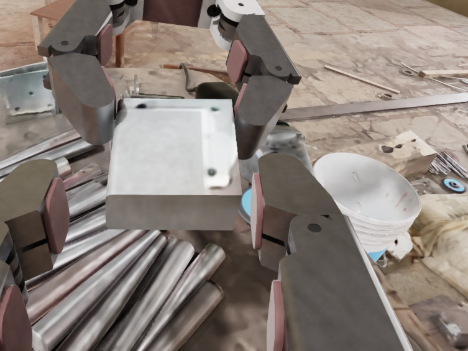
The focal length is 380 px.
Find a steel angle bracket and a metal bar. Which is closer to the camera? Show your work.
Steel angle bracket: pixel (165, 176), depth ≈ 20.8 cm
Metal bar: pixel (125, 332), depth ≈ 29.8 cm
Depths: 20.8 < 29.8
Answer: steel angle bracket
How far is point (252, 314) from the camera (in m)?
0.354
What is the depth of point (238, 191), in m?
0.203
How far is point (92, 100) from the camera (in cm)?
21.9
